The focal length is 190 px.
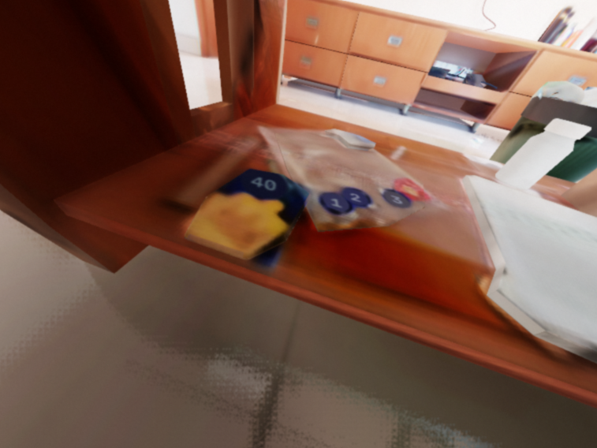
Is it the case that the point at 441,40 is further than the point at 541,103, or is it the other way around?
the point at 441,40

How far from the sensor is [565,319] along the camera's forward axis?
146 millimetres

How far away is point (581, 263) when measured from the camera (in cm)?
20.3

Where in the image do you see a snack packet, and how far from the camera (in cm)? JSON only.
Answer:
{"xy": [272, 208], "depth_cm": 18.4}

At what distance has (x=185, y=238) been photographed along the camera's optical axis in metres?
0.149

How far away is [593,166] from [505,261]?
66.5 cm

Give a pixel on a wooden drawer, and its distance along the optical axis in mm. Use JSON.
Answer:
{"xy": [330, 21], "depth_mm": 1153}

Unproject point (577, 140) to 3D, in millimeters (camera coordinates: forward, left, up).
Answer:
(467, -689, 208)

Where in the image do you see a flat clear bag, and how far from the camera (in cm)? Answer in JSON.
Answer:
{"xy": [363, 196], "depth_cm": 24.4}

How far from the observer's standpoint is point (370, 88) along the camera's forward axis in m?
1.310

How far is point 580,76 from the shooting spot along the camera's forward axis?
104.5cm

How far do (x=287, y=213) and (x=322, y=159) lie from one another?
16.1cm

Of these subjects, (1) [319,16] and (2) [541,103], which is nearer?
(2) [541,103]

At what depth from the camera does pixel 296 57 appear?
1304mm

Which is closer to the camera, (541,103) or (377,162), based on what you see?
(377,162)

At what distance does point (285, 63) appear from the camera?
1340mm

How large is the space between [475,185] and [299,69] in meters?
1.494

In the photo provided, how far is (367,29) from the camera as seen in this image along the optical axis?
1.135 m

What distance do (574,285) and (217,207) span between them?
13.27 inches

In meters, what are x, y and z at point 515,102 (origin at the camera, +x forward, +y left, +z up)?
(1.174, -1.345, 0.763)

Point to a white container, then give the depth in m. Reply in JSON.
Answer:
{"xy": [534, 154], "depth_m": 0.333}
